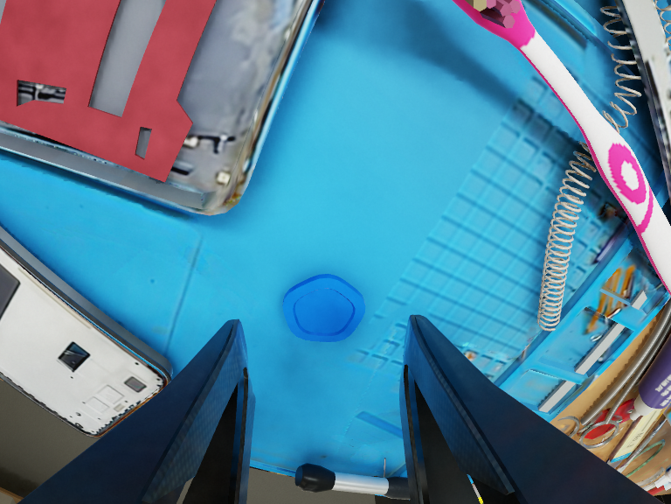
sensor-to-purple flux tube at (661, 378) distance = 15.0 cm
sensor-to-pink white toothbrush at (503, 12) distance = 6.2 cm
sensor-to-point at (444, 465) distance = 8.2 cm
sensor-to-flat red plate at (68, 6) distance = 7.2 cm
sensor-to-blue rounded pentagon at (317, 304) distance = 12.8 cm
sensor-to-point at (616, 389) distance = 16.7 cm
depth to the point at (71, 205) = 10.9 cm
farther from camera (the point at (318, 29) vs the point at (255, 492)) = the point at (255, 492)
